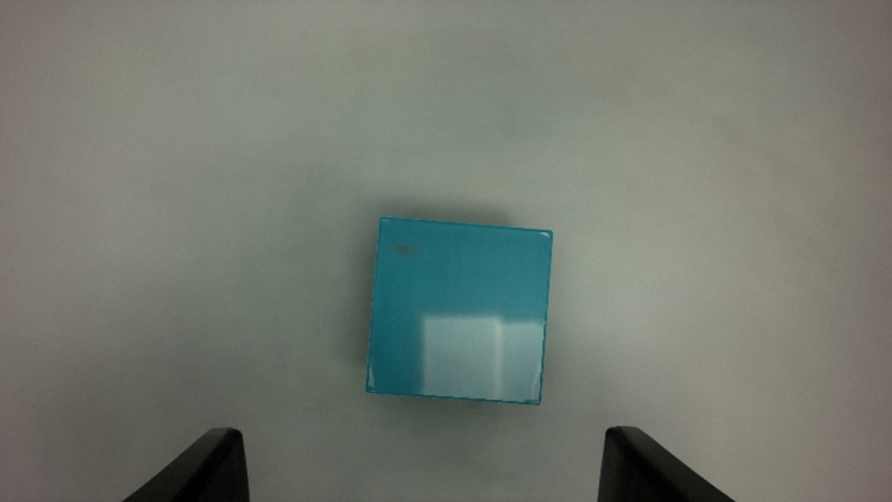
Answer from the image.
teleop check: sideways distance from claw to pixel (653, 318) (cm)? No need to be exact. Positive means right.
7
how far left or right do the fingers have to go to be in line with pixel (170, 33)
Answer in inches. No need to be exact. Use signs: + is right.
-3
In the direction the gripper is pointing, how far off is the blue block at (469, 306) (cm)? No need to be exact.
3
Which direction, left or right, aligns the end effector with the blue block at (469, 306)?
right
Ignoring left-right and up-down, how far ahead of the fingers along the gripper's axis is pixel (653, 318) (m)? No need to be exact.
0.07
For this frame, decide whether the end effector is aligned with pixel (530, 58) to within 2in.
nope
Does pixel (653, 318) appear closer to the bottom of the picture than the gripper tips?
nope
